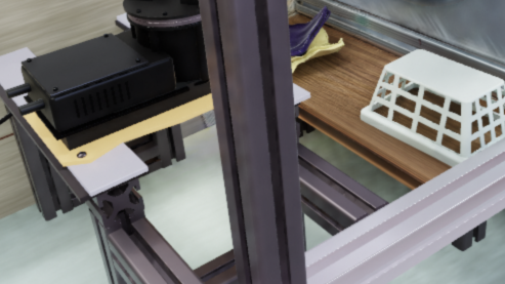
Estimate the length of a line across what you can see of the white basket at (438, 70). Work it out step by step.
True size ≈ 10.1 cm
Edges: (425, 152), (468, 66)
Size in the image = √((468 − 425)² + (152 − 66)²) = 96 px
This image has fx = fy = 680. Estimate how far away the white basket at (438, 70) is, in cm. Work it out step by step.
Depth = focal length × true size / size in the image = 680 × 10.1 / 96 = 71.5 cm
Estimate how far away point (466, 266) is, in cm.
72.6
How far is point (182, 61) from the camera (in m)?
0.632
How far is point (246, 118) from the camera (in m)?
0.406
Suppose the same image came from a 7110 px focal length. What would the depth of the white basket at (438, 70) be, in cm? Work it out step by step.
Depth = focal length × true size / size in the image = 7110 × 10.1 / 96 = 748.0 cm
